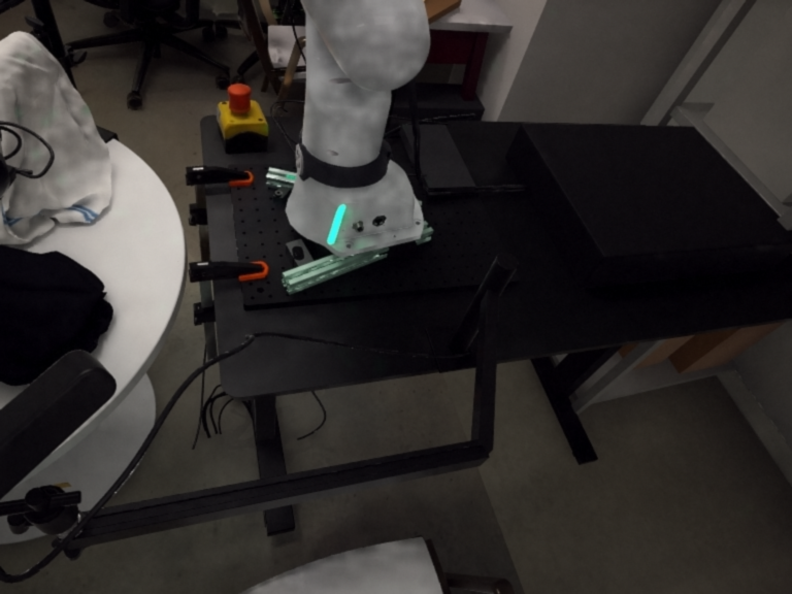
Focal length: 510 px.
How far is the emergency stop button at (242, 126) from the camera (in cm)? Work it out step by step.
Real span ≈ 11.8 cm
Endpoints: (239, 83), (244, 153)
Span in the image = √((244 - 239)² + (153 - 83)²) = 70 px
Distance from the camera = focal length · real span / span in the image = 510 · 11.8 / 70 = 86.0 cm
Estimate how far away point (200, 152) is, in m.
2.13
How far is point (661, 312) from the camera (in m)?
0.92
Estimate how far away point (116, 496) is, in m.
1.33
